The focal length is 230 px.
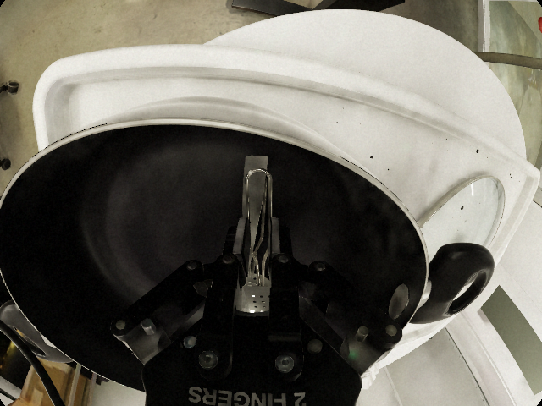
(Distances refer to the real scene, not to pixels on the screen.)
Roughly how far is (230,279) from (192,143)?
9.0cm

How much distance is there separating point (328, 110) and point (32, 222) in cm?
19.7

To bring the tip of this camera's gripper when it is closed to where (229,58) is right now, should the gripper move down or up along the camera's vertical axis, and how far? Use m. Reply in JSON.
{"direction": "up", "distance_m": 0.094}

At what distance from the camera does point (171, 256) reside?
0.19m

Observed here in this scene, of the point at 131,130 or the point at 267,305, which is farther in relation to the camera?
the point at 267,305

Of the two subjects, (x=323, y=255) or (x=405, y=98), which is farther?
(x=323, y=255)

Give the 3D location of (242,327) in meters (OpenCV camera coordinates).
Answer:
(-0.012, 0.051, 0.084)

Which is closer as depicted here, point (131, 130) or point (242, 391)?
point (242, 391)

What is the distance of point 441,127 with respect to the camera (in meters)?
0.14

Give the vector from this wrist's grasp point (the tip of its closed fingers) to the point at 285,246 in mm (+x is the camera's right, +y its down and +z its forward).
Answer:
(17, 7, -28)

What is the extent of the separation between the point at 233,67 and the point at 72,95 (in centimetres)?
12.1

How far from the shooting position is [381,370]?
73.7 cm

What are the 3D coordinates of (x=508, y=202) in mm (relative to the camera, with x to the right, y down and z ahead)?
(403, -1, 242)

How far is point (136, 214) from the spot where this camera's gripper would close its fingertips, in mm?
99

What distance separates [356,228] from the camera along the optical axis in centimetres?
16.8

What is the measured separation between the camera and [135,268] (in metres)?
0.19

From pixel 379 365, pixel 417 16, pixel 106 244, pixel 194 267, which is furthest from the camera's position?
pixel 417 16

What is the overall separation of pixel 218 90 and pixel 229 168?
0.05 metres

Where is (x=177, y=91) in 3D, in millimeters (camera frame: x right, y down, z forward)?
(-59, -70, 126)

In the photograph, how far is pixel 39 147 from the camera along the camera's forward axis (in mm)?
99

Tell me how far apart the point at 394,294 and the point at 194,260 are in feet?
0.40

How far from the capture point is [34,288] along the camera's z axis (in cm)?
8.4

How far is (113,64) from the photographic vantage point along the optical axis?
0.296ft

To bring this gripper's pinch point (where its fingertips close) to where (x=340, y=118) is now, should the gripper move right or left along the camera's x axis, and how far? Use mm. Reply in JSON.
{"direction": "right", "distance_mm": 57}

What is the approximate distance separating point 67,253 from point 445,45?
35.8 cm

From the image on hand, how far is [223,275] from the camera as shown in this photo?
0.11 m

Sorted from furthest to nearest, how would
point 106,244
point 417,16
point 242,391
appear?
1. point 417,16
2. point 106,244
3. point 242,391
